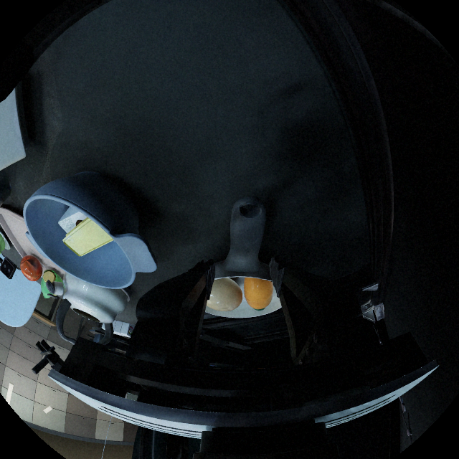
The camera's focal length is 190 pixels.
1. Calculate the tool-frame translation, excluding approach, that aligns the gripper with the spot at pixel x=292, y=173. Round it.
right by 4 centimetres, up by 6 centimetres
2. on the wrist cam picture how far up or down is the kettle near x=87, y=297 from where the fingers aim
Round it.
down by 9 centimetres
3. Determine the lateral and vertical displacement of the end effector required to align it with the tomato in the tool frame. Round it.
left by 37 centimetres, down by 9 centimetres
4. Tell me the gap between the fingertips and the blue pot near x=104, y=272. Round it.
15 centimetres
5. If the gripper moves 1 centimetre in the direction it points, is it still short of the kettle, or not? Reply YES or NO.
YES
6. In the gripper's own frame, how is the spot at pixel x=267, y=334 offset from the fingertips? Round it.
right by 8 centimetres, down by 34 centimetres, forward by 15 centimetres
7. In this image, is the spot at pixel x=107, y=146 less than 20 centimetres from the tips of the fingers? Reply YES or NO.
YES
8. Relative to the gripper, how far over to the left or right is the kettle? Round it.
left by 21 centimetres
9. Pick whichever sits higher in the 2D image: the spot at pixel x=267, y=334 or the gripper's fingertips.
the gripper's fingertips
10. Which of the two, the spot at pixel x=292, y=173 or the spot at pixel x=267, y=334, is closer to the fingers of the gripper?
the spot at pixel x=292, y=173
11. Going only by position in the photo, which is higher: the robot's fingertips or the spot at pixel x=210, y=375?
the robot's fingertips
